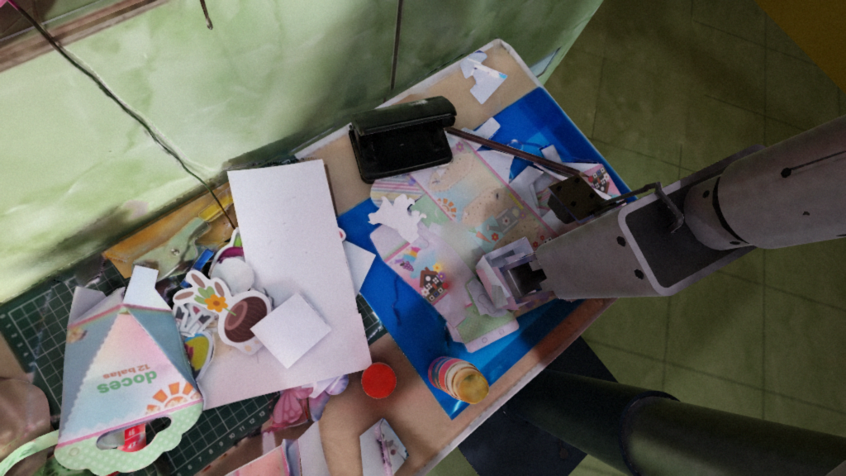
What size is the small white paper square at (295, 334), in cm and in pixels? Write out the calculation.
True size ≈ 4.9 cm
Edges: (273, 310), (308, 349)
Size in pixels = √((308 - 273)² + (349 - 310)²) = 52 px
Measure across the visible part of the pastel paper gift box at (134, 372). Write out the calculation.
True size ≈ 15.4 cm
Edges: (124, 472), (145, 267)
Size in pixels = √((145 - 124)² + (472 - 267)²) = 206 px
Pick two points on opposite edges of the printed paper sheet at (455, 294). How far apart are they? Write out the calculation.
True size ≈ 16.3 cm
Edges: (392, 228), (498, 339)
Size in pixels = √((498 - 392)² + (339 - 228)²) = 153 px
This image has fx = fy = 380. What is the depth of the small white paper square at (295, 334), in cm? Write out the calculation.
Depth = focal length × true size / size in pixels = 380 × 4.9 / 52 = 35.8 cm
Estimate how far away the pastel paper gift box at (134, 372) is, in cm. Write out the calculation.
Depth = focal length × true size / size in pixels = 380 × 15.4 / 206 = 28.4 cm
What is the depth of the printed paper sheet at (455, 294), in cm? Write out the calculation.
Depth = focal length × true size / size in pixels = 380 × 16.3 / 153 = 40.5 cm
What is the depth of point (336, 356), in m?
0.357
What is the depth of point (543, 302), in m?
0.415
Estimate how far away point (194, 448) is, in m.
0.339
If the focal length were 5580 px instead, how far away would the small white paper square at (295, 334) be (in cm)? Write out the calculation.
Depth = focal length × true size / size in pixels = 5580 × 4.9 / 52 = 525.8 cm
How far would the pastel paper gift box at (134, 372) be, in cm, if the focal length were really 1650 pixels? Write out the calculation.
Depth = focal length × true size / size in pixels = 1650 × 15.4 / 206 = 123.3 cm
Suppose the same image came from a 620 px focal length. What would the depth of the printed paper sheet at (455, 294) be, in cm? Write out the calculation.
Depth = focal length × true size / size in pixels = 620 × 16.3 / 153 = 66.1 cm
